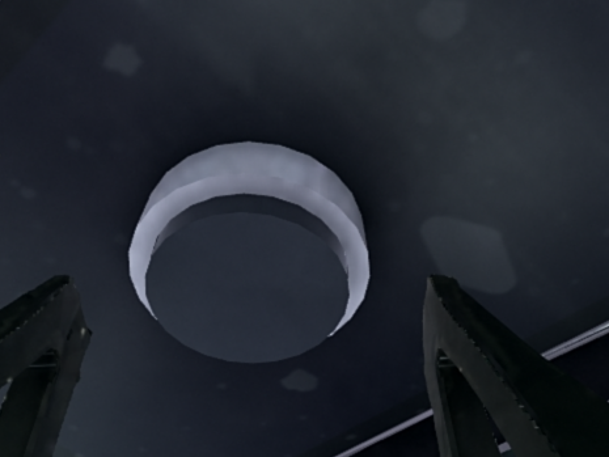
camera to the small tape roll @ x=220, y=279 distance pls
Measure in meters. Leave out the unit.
0.106
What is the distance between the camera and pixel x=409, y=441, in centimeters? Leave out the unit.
21.0
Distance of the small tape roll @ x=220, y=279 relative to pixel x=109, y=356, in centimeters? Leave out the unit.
6.4
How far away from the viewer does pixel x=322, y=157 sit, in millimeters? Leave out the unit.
112
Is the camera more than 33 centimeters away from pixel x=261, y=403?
No
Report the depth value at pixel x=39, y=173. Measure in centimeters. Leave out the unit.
11.4
